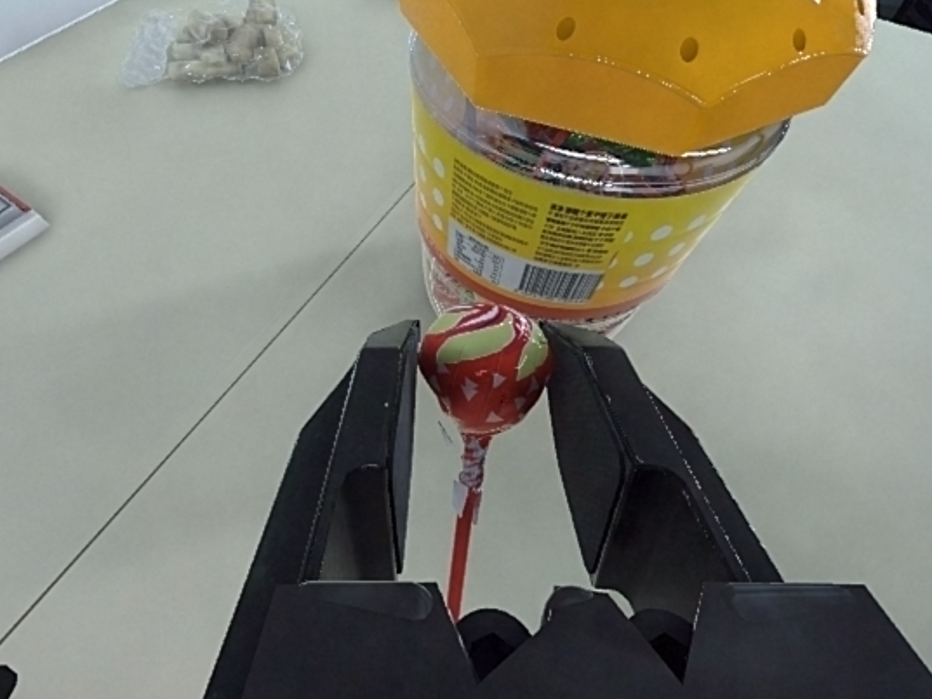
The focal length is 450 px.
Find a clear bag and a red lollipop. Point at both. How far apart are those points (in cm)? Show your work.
Clear bag: at (244, 21), depth ≈ 39.7 cm
Red lollipop: at (473, 345), depth ≈ 8.2 cm
Offset across the image ≈ 32.5 cm
Depth offset = 39.7 − 8.2 = 31.5 cm
Straight-line distance = √(offset across the image² + depth offset²) = √(32.5² + 31.5²) = 45.3 cm
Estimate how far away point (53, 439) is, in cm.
25.4
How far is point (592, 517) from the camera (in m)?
0.068
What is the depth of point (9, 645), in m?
0.208
